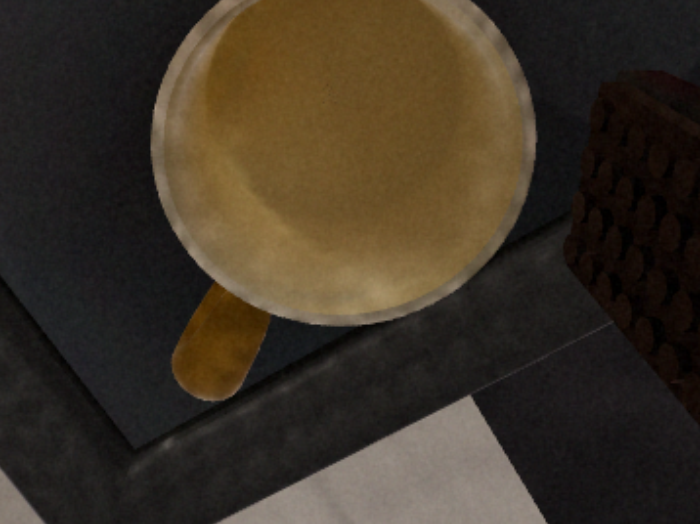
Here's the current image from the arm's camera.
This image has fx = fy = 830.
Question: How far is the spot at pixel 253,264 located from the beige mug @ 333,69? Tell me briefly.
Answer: Around 0.079 meters, point to point.

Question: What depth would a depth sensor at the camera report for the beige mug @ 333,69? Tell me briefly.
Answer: Around 0.268 meters.

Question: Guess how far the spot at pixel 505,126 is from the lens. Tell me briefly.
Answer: I'd say 0.211 meters.

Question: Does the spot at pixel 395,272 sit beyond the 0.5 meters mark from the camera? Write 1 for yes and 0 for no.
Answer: 0

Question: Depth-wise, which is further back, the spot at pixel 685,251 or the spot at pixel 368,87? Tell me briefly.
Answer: That's the spot at pixel 368,87.

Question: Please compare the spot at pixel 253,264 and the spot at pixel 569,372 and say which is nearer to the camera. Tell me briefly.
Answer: The spot at pixel 253,264 is closest.

